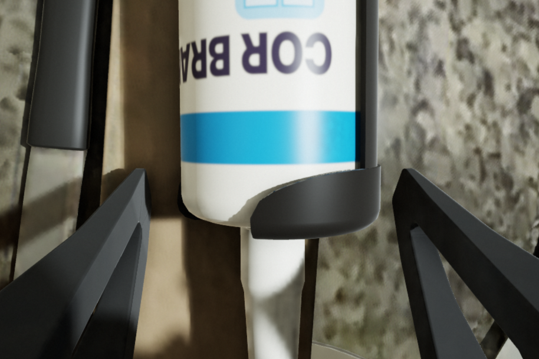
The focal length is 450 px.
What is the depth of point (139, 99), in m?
0.135
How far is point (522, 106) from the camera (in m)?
0.193
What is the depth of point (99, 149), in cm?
15.4
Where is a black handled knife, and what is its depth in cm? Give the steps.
Pixel: (66, 11)
Edge pixels: (31, 102), (91, 108)
Apparent size = √((91 - 31)² + (108 - 102)²) = 60 px
True size ≈ 1.8 cm
Distance from the camera = focal length × true size / apparent size = 450 × 1.8 / 60 = 13.5 cm
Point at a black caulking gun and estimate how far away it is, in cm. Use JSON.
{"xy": [346, 208], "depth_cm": 9.6}
